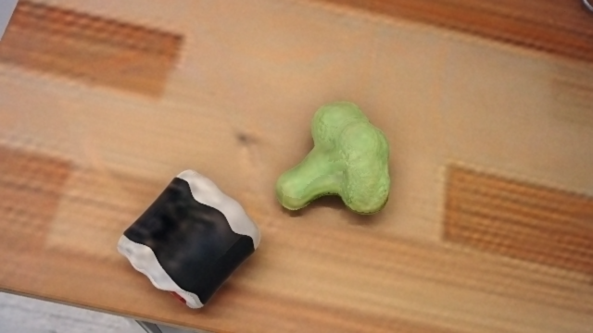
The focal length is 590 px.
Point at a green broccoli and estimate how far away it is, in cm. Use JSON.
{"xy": [358, 143], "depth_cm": 18.7}
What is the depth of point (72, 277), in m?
0.19
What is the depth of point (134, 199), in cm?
20.2
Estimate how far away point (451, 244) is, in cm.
21.0
